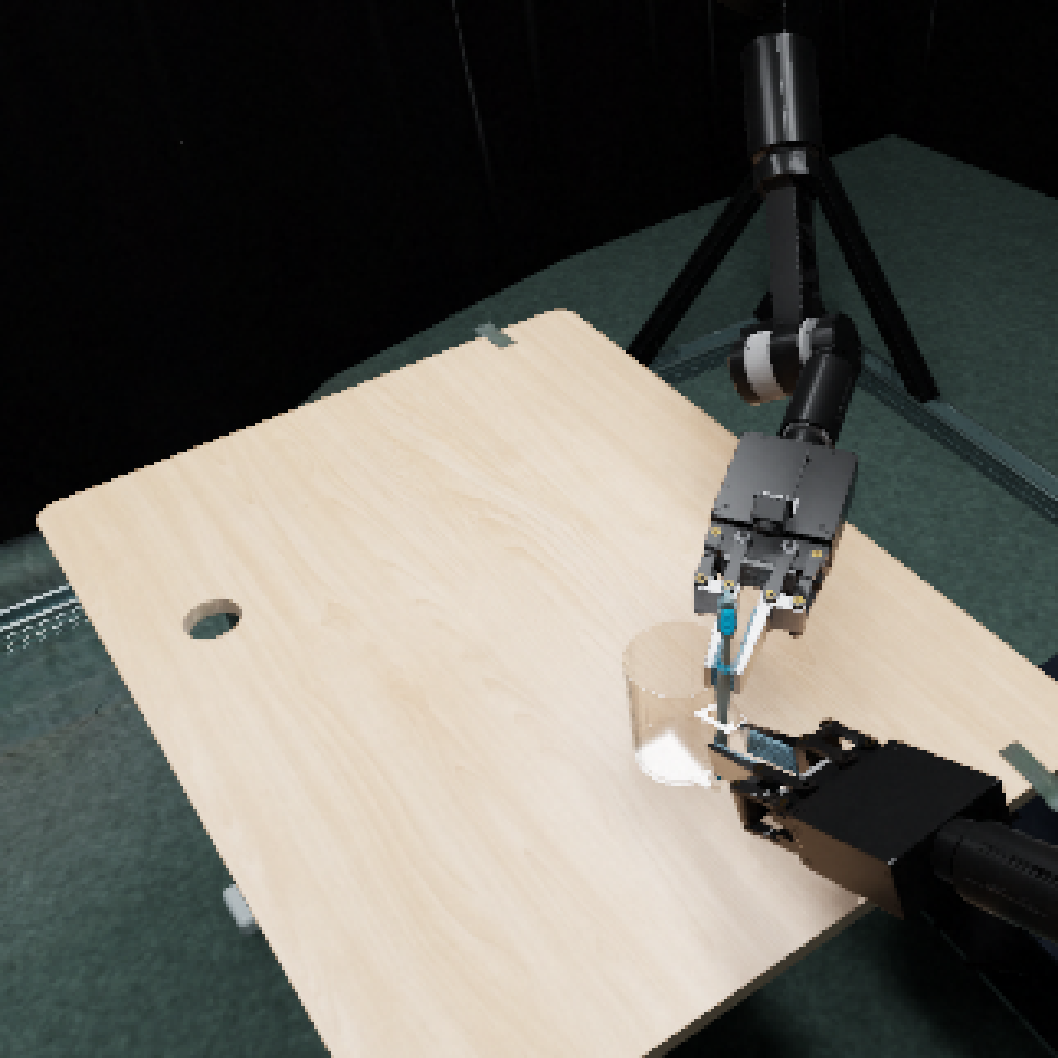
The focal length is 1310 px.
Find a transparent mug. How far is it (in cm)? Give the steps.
Position in the image: (660, 686)
Edge pixels: (675, 622), (697, 782)
Size in pixels = sqrt((697 - 675)^2 + (782 - 622)^2) = 162 px
Physical size: about 11.9 cm
Distance from the camera = focal length * physical size / size in pixels = 1310 * 11.9 / 162 = 96.2 cm
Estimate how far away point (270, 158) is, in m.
2.287
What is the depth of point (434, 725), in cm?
102.4
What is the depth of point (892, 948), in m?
1.577
